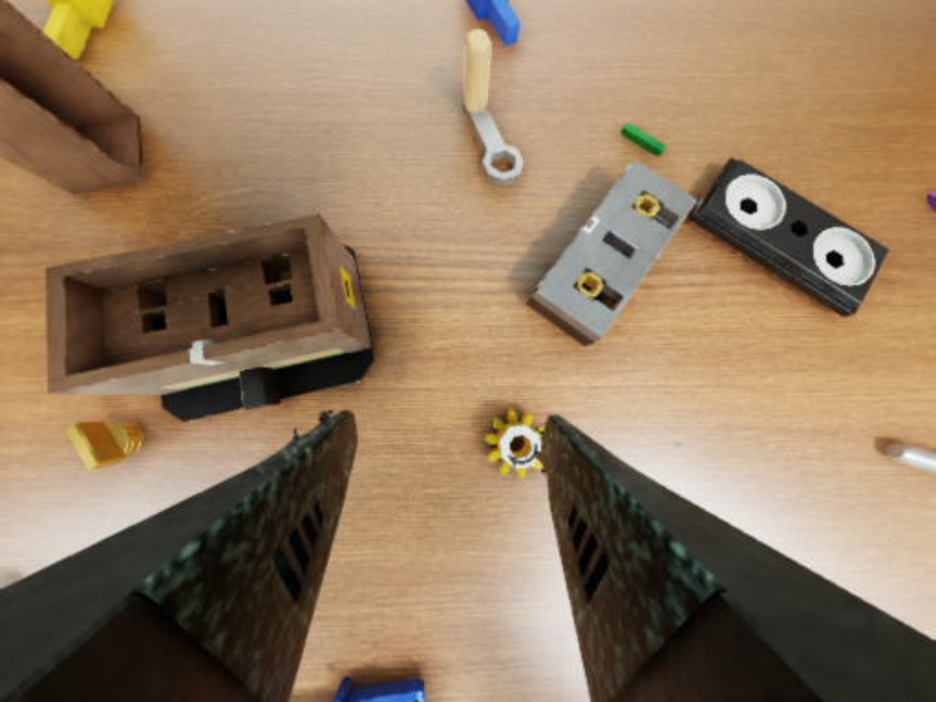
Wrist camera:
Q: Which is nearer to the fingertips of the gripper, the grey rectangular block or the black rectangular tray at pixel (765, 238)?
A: grey rectangular block
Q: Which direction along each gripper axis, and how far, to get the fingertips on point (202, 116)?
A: 19.5 cm left / 11.6 cm up / 21.7 cm forward
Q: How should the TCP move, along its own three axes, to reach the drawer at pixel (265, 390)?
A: 11.3 cm left / 3.6 cm down / 7.0 cm forward
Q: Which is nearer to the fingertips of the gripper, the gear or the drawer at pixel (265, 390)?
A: gear
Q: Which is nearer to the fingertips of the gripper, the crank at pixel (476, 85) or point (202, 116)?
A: crank
